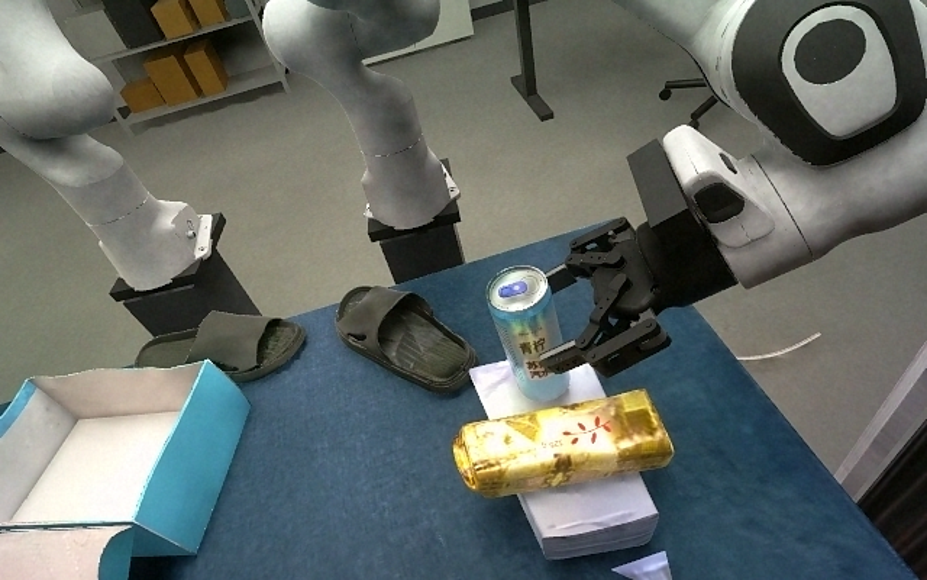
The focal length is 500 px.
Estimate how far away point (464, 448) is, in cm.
45.1
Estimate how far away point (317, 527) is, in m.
0.557
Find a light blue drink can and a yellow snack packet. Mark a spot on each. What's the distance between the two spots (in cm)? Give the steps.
Light blue drink can: pixel (523, 305), depth ≈ 41.6 cm
Yellow snack packet: pixel (598, 442), depth ≈ 41.7 cm
Difference across the image ≈ 13.1 cm
Depth difference = 41.7 - 41.6 = 0.1 cm
Total distance = √(difference across the image² + depth difference²) = √(13.1² + 0.1²) = 13.1 cm
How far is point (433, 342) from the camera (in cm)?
69.7
